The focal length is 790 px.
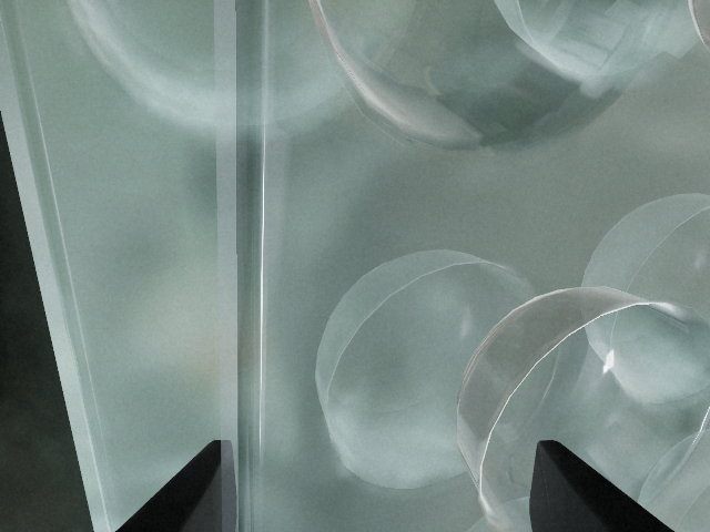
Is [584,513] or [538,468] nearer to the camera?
[584,513]

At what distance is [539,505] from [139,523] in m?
0.059

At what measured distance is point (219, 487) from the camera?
0.108 m

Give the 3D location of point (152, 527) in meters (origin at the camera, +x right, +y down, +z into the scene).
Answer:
(-0.022, 0.029, 0.088)

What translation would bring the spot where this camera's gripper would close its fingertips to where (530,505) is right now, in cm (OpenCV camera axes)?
(2.3, 0.5, 0.1)

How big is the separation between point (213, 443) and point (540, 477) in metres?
0.048

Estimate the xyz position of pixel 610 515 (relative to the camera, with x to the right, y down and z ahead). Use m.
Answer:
(0.029, 0.029, 0.091)

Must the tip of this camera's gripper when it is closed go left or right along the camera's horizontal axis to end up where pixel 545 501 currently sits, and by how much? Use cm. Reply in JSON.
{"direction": "right", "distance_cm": 2.3}

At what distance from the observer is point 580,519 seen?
97mm

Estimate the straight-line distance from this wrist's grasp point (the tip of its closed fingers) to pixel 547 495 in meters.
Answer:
0.025

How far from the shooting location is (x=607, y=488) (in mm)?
99

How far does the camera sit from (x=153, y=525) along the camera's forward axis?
3.47 inches

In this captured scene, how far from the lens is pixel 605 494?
0.318 ft

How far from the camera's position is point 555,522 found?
0.108 metres

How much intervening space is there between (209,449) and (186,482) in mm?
13

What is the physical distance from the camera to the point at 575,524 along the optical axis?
3.91 inches

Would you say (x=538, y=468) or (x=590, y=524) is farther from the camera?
(x=538, y=468)

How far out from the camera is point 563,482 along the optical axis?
0.342 ft

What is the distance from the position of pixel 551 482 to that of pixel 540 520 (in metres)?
0.010

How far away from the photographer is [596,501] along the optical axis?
9.5cm

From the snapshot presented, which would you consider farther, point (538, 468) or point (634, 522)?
point (538, 468)

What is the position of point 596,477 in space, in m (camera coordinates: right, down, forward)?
(0.031, 0.027, 0.103)
